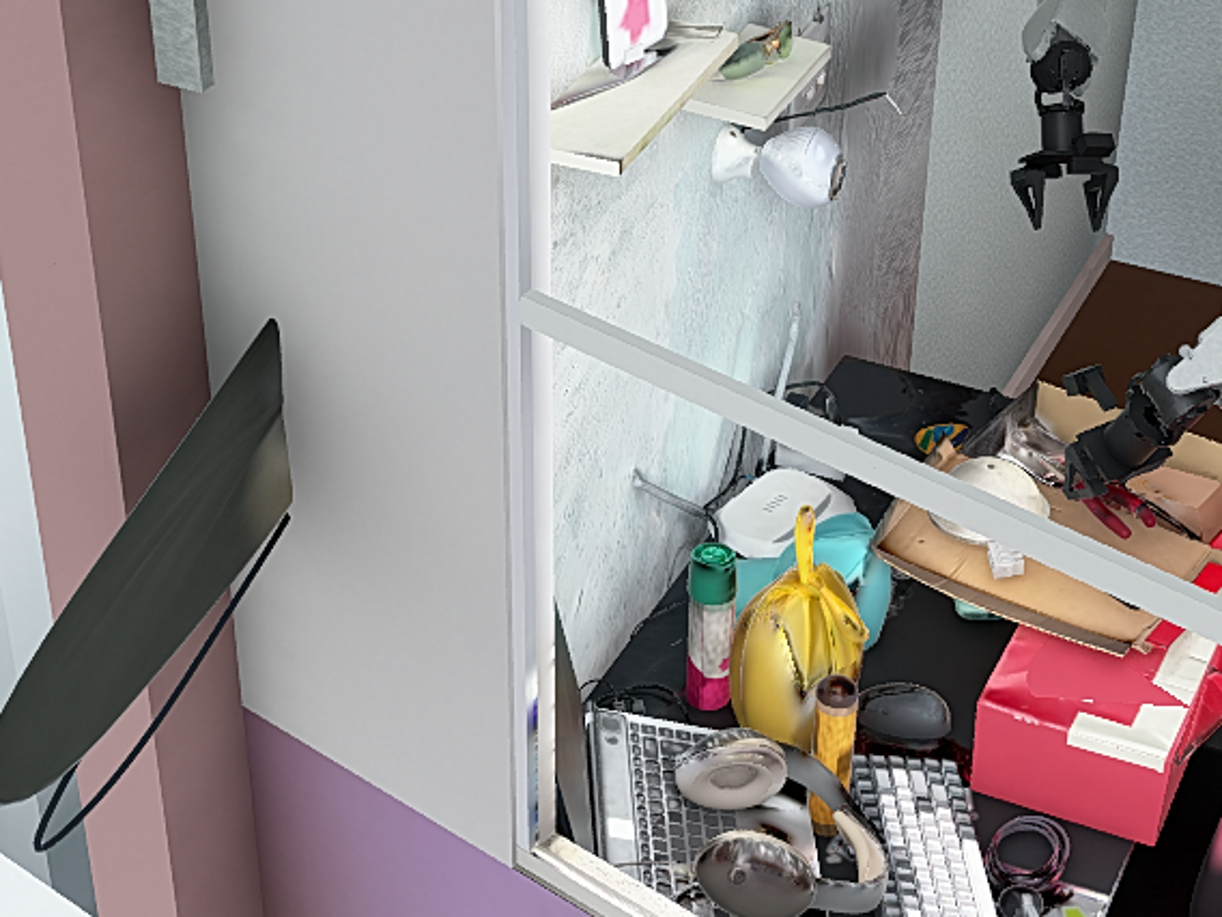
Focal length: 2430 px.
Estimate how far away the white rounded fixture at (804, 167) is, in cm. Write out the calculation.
Real span ≈ 10.1 cm
Edges: (759, 167), (845, 167)
Apparent span = 845 - 759 = 86 px
Depth = focal length * real span / apparent span = 2430 * 10.1 / 86 = 285.4 cm
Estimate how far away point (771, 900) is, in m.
2.33
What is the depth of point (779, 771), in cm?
247.2
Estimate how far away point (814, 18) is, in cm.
307.1
